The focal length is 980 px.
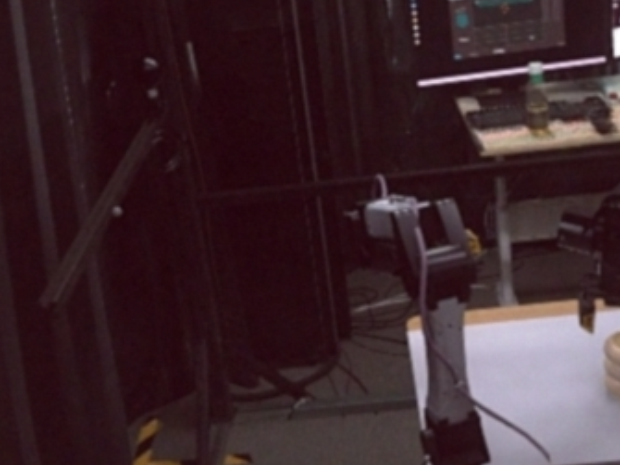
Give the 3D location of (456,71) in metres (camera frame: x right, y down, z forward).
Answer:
(0.471, -0.517, 3.143)

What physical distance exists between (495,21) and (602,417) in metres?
1.71

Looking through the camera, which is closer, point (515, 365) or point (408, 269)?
point (408, 269)

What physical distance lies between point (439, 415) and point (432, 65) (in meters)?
1.91

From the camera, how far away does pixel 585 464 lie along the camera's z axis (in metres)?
1.57

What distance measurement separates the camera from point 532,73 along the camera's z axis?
2832 millimetres

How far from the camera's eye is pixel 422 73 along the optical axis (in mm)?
3147

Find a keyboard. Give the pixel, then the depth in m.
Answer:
(476, 117), 3.024 m

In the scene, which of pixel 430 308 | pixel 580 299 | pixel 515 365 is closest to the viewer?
pixel 430 308

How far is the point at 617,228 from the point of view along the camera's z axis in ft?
5.14

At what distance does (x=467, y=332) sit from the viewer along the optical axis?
2.01m

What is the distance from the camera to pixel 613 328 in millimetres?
1954

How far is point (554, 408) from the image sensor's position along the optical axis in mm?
1724

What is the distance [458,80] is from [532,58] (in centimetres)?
24.4

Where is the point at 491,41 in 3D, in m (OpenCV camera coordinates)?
(0.578, -0.606, 3.104)

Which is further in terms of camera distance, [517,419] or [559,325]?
[559,325]

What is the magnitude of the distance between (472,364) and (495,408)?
16.1 cm

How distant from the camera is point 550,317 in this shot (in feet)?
6.65
